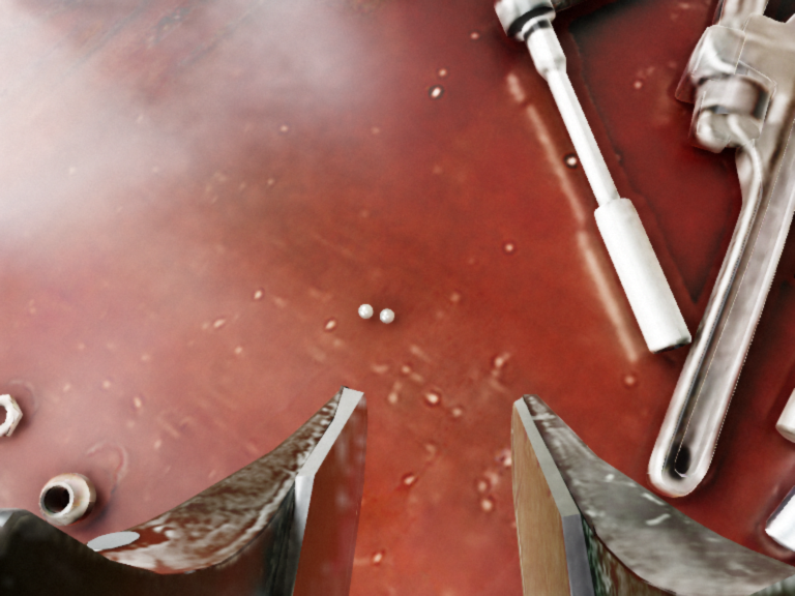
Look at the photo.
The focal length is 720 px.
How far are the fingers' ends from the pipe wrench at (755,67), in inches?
7.0
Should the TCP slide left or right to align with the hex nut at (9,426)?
left
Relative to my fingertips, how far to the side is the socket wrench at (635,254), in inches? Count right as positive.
2.4
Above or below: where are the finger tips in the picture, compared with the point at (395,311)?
Below
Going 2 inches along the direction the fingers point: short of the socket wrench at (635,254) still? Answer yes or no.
Yes
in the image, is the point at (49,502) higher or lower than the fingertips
Lower
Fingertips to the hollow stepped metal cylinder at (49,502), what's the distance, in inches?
5.6
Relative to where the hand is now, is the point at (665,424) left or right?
right
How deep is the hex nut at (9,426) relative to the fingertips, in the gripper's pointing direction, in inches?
1.3
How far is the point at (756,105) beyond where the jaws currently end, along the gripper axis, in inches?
4.8
